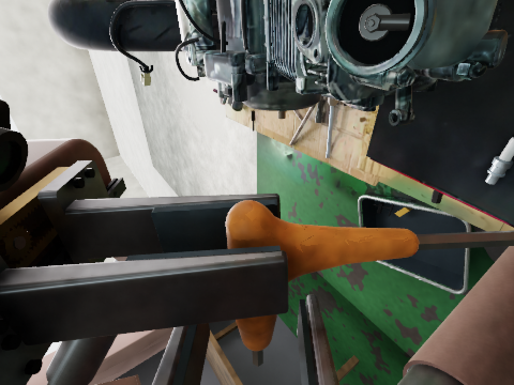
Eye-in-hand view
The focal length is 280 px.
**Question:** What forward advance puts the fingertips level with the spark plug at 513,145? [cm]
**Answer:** 20.6 cm

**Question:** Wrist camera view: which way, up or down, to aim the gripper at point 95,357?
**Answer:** down

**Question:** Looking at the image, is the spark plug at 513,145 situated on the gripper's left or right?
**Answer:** right

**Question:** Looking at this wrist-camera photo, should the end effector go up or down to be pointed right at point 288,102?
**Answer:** up

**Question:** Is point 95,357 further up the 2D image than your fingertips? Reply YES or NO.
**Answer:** NO

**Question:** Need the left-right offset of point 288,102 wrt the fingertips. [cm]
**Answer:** right 3.0 cm

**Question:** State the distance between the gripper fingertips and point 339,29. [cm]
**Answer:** 17.1 cm

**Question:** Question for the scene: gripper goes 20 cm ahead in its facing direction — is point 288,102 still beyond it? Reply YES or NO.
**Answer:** YES

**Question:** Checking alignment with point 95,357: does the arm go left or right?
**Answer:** left

